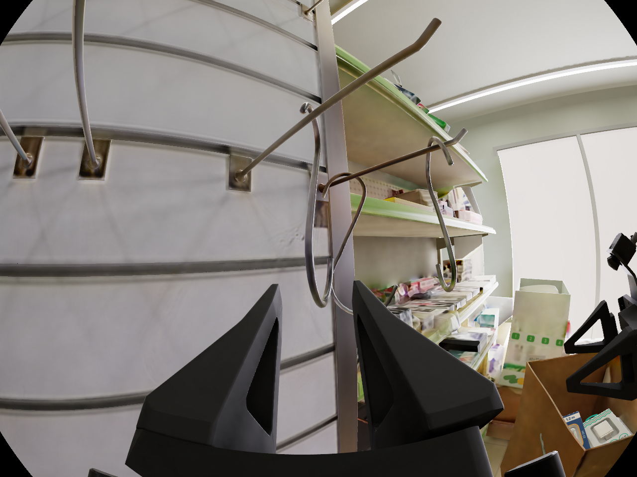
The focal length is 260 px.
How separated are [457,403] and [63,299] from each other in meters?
0.217

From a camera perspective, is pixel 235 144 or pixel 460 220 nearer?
pixel 235 144

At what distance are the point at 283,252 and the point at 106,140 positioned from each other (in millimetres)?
187

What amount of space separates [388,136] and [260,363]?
0.755 m

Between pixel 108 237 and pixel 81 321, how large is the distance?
6.5cm

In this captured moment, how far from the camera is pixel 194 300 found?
0.182 meters

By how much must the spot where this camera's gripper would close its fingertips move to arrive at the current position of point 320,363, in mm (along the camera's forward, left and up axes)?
(149, -3, -115)

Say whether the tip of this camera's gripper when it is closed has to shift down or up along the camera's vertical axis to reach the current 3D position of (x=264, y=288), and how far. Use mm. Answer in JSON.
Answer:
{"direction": "down", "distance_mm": 21}

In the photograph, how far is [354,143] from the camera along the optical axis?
764 millimetres

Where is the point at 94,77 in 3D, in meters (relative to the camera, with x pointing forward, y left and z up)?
(0.124, 0.186, 0.134)

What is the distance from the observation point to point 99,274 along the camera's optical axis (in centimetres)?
13.3

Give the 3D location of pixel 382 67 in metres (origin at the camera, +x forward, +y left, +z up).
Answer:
(0.100, -0.030, 0.081)

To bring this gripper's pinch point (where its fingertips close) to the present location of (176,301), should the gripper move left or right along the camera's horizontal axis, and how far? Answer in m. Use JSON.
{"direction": "left", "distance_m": 0.108}

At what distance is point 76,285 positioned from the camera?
120mm

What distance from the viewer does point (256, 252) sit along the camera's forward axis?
0.225m

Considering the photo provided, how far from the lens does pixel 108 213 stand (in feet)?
0.465

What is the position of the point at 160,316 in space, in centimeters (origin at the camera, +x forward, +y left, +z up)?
(16.2, 11.9, -5.9)

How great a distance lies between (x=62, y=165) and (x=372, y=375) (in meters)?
0.234

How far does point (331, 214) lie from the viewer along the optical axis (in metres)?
0.288

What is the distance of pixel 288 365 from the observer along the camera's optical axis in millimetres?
233

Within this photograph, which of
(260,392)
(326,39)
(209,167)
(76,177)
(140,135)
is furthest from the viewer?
(326,39)

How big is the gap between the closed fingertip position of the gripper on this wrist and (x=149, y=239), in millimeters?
136

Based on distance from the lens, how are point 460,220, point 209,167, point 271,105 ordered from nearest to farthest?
point 209,167, point 271,105, point 460,220

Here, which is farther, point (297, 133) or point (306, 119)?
point (297, 133)

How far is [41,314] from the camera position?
0.096m

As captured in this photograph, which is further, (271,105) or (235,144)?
(271,105)

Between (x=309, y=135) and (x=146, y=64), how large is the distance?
0.637ft
